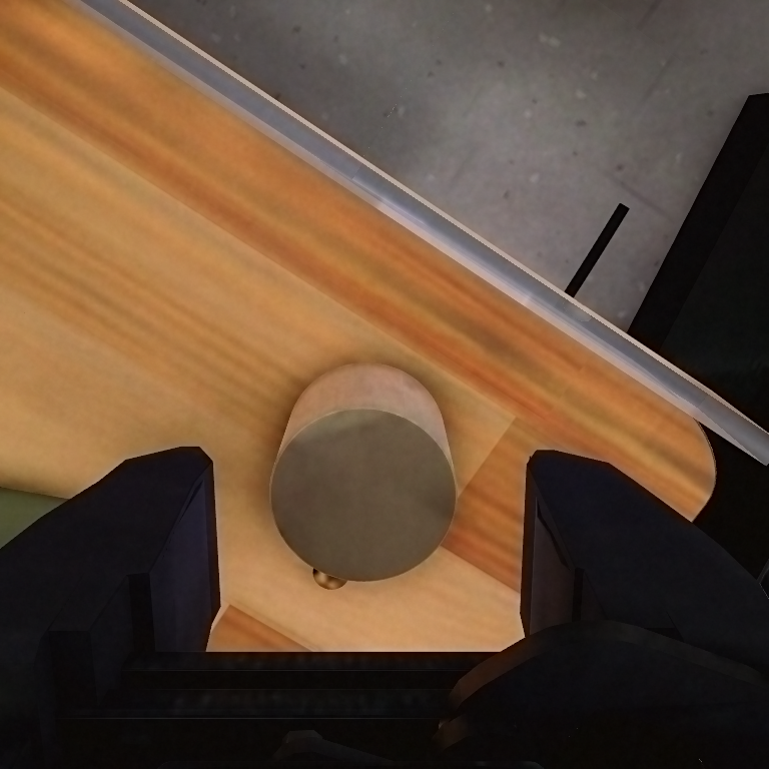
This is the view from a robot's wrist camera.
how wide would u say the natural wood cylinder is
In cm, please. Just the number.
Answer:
2.8
